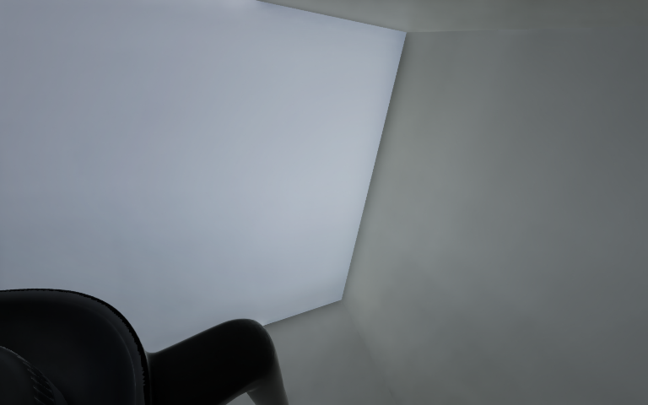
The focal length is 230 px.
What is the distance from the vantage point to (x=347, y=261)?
0.868ft

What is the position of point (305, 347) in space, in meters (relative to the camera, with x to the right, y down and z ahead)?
(-0.020, 0.155, 0.246)

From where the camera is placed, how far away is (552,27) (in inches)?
3.33

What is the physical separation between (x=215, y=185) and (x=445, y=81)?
0.506 feet

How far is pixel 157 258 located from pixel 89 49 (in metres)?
0.13

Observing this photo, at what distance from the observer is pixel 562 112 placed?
8.7 centimetres

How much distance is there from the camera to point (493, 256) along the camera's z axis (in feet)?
0.38

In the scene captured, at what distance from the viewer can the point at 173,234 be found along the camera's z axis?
6.36 inches

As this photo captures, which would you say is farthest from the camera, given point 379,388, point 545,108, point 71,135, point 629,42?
point 379,388

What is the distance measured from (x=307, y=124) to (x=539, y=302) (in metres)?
0.16

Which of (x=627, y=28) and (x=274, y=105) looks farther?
(x=274, y=105)

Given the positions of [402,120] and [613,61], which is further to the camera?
[402,120]

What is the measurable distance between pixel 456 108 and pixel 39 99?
20.0 centimetres

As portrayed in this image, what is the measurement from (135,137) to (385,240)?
0.18 meters

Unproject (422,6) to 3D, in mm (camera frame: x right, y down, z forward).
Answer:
(34, -69, 80)

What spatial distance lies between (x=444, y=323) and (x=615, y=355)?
7.7 centimetres

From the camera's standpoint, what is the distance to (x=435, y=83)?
0.439 feet

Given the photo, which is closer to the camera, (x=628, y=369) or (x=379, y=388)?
(x=628, y=369)

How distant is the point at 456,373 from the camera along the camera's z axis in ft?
0.48

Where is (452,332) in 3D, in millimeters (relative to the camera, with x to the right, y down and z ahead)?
(82, 83, 145)

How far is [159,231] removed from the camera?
0.16 meters

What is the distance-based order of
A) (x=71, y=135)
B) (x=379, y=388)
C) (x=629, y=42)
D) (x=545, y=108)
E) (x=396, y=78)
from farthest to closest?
1. (x=379, y=388)
2. (x=396, y=78)
3. (x=71, y=135)
4. (x=545, y=108)
5. (x=629, y=42)

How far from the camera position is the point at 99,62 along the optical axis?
4.09 inches
